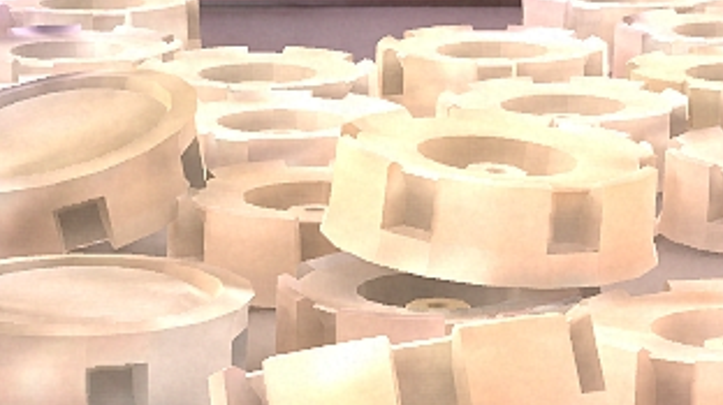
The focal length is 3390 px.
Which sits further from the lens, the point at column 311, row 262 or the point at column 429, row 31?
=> point at column 429, row 31
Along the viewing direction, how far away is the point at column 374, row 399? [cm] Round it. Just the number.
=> 50
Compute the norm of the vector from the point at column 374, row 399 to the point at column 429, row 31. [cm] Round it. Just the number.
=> 43
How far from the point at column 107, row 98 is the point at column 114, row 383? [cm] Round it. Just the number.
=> 13
